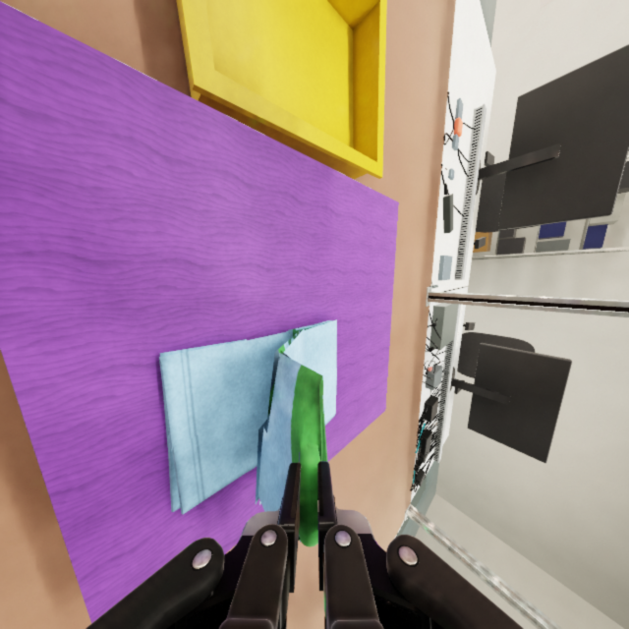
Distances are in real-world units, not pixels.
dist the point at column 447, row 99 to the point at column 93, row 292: 118.1 centimeters
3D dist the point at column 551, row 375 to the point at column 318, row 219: 148.8 centimeters
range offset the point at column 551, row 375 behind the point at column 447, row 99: 27.5 centimeters
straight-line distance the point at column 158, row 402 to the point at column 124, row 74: 23.7 centimeters
